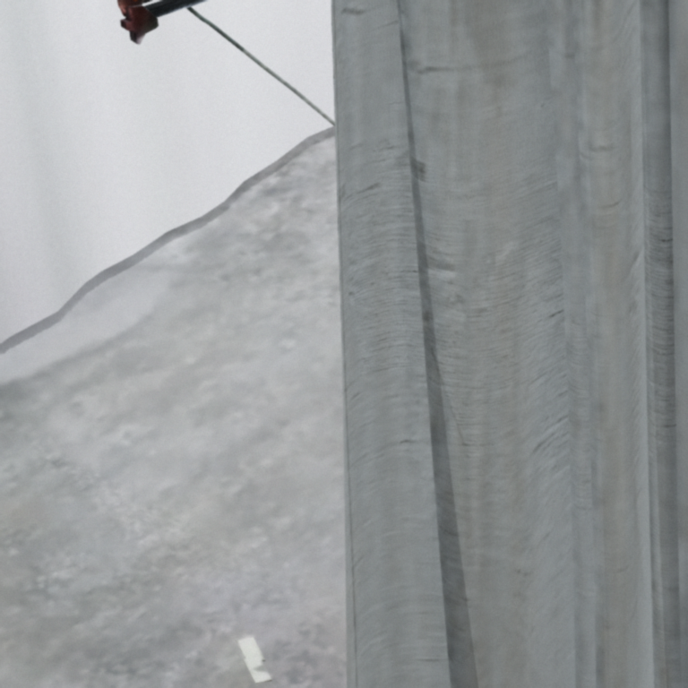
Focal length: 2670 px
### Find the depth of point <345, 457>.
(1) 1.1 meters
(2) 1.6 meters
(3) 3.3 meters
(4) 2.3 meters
(4) 2.3 meters

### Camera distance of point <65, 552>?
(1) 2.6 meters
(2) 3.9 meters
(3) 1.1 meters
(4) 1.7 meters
(2) 3.9 meters

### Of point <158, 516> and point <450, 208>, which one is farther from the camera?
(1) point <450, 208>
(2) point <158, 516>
(2) point <158, 516>

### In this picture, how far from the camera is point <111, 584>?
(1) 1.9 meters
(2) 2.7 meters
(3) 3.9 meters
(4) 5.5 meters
(3) 3.9 meters

